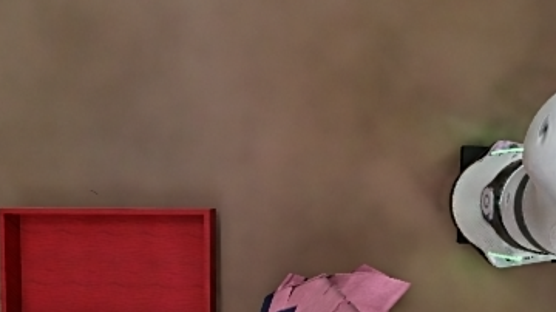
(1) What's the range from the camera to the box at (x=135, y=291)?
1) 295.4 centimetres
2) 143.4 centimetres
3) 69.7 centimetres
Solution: 3)
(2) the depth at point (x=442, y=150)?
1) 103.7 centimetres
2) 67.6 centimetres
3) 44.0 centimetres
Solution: 2)
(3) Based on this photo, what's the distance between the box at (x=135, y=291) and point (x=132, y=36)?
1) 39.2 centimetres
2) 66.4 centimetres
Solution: 1)
